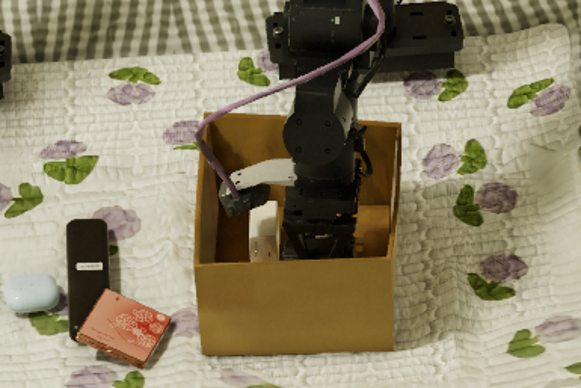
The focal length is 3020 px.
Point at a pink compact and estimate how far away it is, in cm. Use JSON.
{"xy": [122, 334], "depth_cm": 282.6}
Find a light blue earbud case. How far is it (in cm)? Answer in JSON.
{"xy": [30, 286], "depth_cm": 288.3}
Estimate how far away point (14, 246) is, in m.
2.958
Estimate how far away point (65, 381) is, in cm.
280.6
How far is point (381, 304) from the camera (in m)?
2.784
